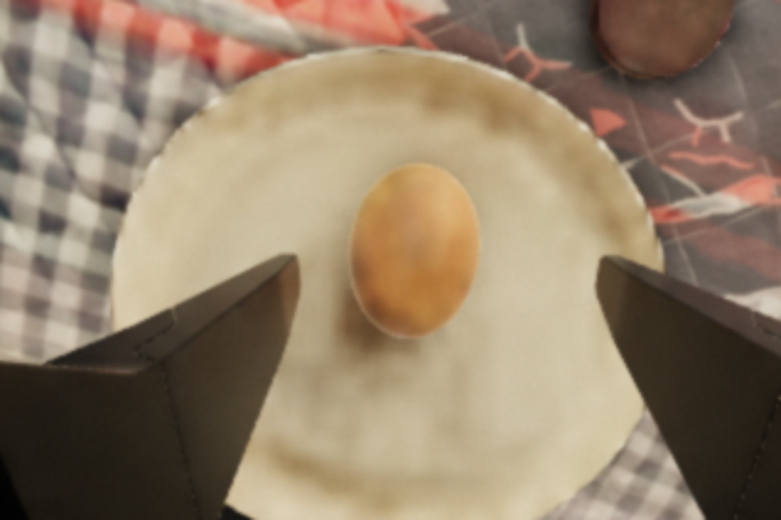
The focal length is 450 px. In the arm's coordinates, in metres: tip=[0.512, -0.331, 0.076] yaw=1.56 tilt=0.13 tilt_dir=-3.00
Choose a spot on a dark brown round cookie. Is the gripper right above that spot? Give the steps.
Dark brown round cookie: pixel (652, 23)
Spot straight below the gripper: (444, 248)
Error right in the picture ≈ 0.068 m
Error up in the picture ≈ 0.068 m
Picture right, in the arm's axes = (cos(yaw), sin(yaw)) = (cos(1.56), sin(1.56)) = (0.011, 1.000)
Picture up, in the arm's axes = (-sin(yaw), cos(yaw)) = (-1.000, 0.011)
Move = error right * picture right + error up * picture up = 0.068 * (0.011, 1.000) + 0.068 * (-1.000, 0.011) = (-0.067, 0.069) m
Target = tip + move = (0.512, -0.331) + (-0.067, 0.069) = (0.445, -0.262) m
Length of the move = sqrt((-0.067)^2 + 0.069^2) = 0.096 m
Lined up (within 0.02 m)? 0.096 >= 0.02, so no
